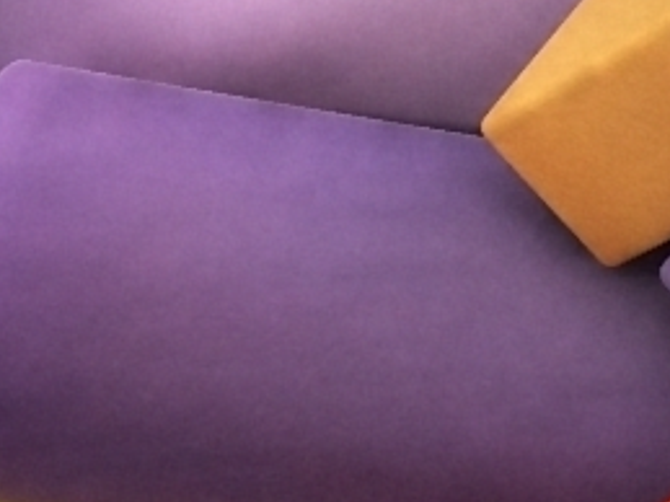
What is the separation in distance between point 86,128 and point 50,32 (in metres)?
0.028

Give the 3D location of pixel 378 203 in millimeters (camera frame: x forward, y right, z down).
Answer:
(370, 3, -4)

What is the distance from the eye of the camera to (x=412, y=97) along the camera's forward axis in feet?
1.283

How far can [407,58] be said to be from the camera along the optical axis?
393mm

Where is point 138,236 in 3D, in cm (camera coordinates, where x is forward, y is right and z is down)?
(36.9, -1.5, -0.1)

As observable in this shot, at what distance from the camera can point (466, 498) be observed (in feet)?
1.208

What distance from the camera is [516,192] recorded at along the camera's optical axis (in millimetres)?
371

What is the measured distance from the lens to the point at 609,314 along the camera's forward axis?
0.365 meters

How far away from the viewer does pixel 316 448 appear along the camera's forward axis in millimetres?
368

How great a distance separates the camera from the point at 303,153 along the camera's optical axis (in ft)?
1.225

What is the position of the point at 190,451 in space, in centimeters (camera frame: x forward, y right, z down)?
(37.1, -1.1, 1.6)

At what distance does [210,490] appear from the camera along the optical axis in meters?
0.373

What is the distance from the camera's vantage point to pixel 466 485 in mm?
367
